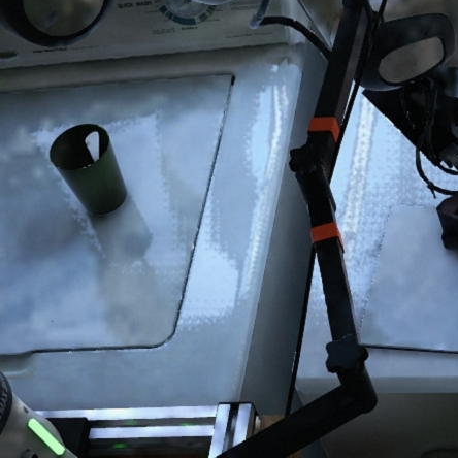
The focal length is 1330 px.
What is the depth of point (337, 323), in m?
1.005
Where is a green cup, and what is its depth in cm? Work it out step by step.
Position in the image: (94, 183)
Edge pixels: (67, 130), (120, 205)
Size in pixels = sqrt((120 - 67)^2 + (205 - 130)^2) = 92 px
Physical size ≈ 11.4 cm
Distance = focal length * physical size / size in pixels = 1330 * 11.4 / 92 = 164.8 cm
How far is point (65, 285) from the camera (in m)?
1.606
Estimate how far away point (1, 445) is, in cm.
130.8
